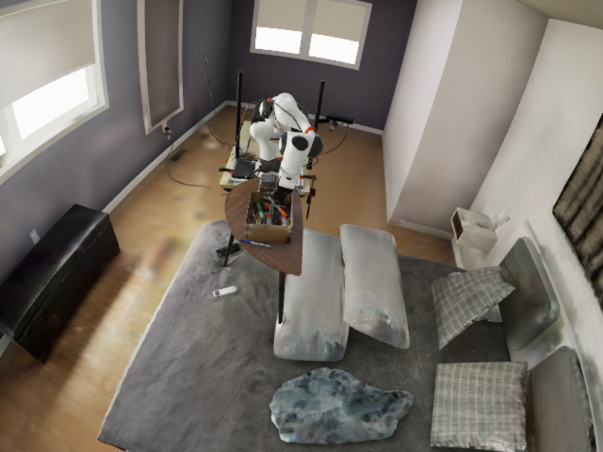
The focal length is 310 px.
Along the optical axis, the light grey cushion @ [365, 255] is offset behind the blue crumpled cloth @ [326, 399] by 0.41 m.
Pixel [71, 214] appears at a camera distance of 2.00 m.
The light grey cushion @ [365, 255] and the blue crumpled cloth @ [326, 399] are 0.79 m apart.
